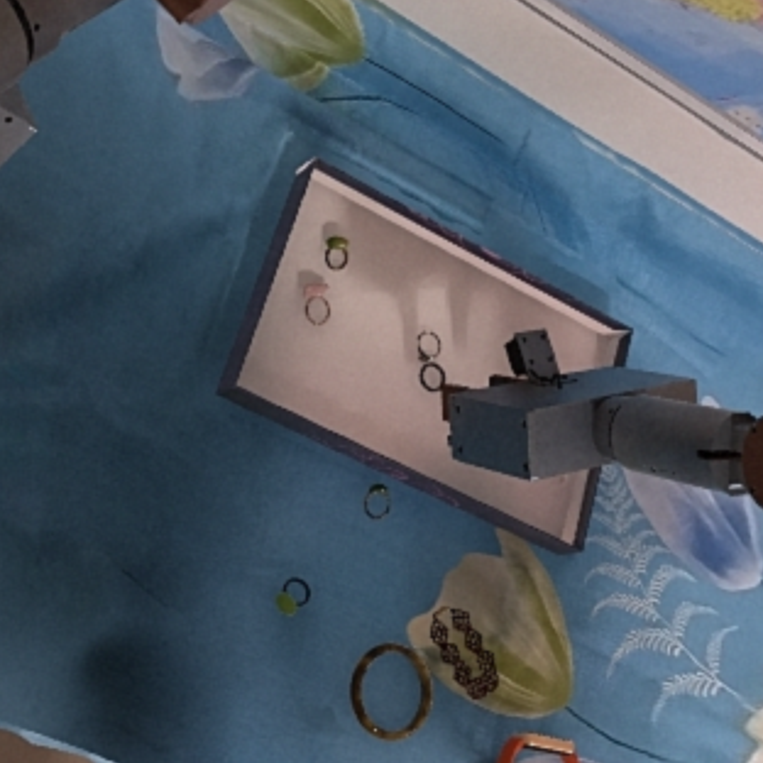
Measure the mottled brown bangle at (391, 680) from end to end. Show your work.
True size ≈ 6.3 cm
Edge pixels: (391, 643), (391, 740)
Size in pixels = 740 - 643 = 97 px
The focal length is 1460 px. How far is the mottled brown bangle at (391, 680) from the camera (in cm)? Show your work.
Depth = focal length × true size / size in pixels = 1460 × 6.3 / 97 = 94.8 cm
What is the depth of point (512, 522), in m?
1.076
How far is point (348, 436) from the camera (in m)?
1.060
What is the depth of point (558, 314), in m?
1.183
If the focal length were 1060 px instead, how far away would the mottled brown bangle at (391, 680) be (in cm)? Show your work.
Depth = focal length × true size / size in pixels = 1060 × 6.3 / 97 = 68.8 cm
